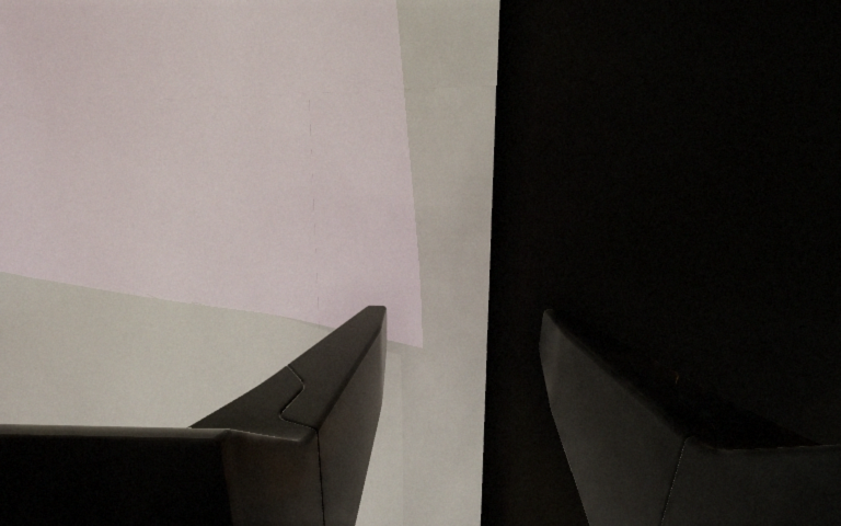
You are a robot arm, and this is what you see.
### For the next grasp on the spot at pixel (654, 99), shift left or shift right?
right

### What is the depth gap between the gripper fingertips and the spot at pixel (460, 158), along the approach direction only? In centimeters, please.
1.9

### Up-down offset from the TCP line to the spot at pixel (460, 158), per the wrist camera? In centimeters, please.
up 3.4

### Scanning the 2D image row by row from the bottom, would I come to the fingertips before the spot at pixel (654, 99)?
yes

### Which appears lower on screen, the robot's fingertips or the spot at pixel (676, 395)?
the spot at pixel (676, 395)

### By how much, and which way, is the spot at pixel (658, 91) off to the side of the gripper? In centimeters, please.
right 4.0

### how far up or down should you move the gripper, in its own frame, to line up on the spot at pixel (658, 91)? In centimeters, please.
up 4.9

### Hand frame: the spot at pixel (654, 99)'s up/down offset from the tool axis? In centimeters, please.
up 4.8

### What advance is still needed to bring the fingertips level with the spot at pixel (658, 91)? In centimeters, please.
1.4

